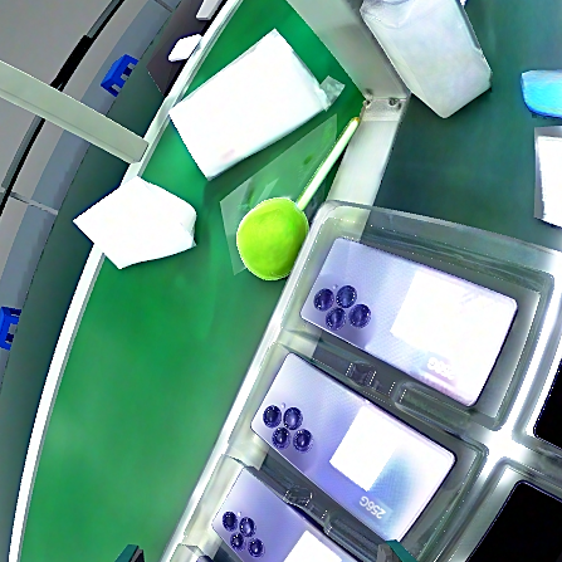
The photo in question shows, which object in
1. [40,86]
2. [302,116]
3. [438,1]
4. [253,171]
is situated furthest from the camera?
[40,86]

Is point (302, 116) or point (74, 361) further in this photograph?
point (74, 361)

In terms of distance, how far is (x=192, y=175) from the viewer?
21.68 inches

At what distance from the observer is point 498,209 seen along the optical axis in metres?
0.255

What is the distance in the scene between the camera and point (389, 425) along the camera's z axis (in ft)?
0.795

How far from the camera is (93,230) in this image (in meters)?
0.523

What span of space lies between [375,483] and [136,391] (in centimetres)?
35.2

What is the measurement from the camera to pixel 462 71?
0.261 metres

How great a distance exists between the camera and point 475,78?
270mm

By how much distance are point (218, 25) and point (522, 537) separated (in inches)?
38.07

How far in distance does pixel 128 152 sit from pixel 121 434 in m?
0.508

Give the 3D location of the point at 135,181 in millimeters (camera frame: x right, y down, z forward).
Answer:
(-176, -125, 426)

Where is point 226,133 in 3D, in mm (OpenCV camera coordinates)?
(-67, -193, 462)

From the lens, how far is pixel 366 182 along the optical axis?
33.9 cm

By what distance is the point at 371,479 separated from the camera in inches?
9.22

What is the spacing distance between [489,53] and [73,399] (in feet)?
2.583

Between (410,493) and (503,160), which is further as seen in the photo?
(503,160)
